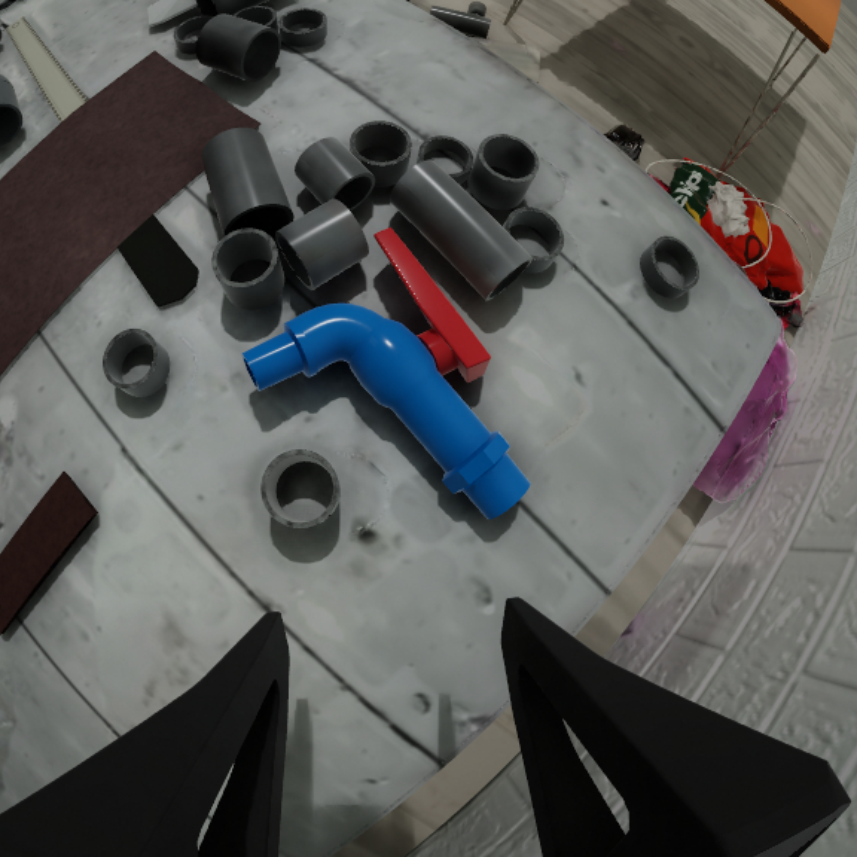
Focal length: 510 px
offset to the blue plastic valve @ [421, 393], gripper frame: 1 centimeter right, then 3 centimeters up, then 8 centimeters forward.
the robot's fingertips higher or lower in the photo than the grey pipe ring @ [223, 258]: Lower.
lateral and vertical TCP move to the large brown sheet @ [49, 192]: 16 centimeters left, then 11 centimeters up.
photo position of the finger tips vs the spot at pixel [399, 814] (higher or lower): Higher.
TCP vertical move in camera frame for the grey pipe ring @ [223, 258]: Up.
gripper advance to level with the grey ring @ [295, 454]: 7 centimeters.
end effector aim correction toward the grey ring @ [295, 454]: 3 centimeters left, then 1 centimeter up.
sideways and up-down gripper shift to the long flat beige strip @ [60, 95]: 18 centimeters left, then 17 centimeters up.
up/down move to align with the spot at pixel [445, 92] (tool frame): 15 centimeters up.
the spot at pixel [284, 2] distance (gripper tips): 32 centimeters.
